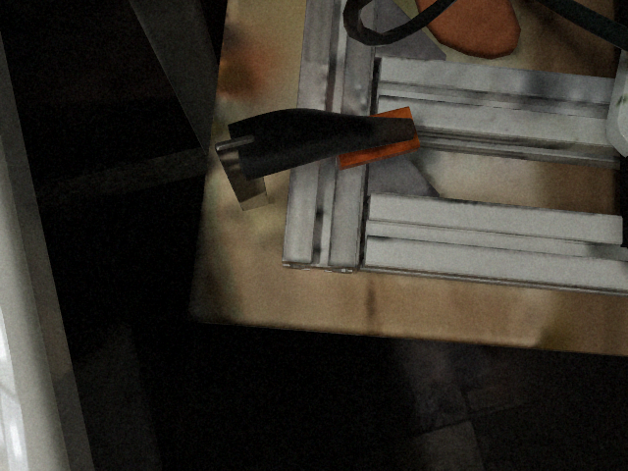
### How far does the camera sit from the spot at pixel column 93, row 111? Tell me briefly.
The camera is separated from the spot at pixel column 93, row 111 by 76.8 cm.

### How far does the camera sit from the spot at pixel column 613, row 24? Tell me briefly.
The camera is separated from the spot at pixel column 613, row 24 by 26.6 cm.

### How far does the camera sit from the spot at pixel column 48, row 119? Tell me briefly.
The camera is separated from the spot at pixel column 48, row 119 by 75.5 cm.

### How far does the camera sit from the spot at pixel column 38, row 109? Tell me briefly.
The camera is separated from the spot at pixel column 38, row 109 by 72.3 cm.

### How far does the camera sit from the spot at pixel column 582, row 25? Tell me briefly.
The camera is separated from the spot at pixel column 582, row 25 by 28.1 cm.

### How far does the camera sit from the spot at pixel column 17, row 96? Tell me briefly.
The camera is separated from the spot at pixel column 17, row 96 by 67.9 cm.

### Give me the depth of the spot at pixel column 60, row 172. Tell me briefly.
The spot at pixel column 60, row 172 lies at roughly 94.6 cm from the camera.

